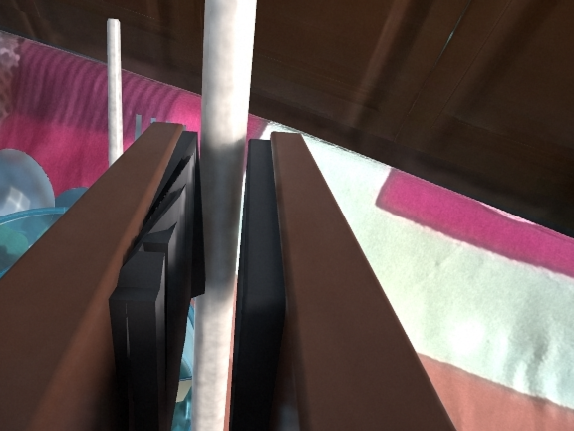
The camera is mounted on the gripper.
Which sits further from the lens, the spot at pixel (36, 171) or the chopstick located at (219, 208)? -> the spot at pixel (36, 171)
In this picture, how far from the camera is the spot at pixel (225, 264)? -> roughly 7.1 centimetres
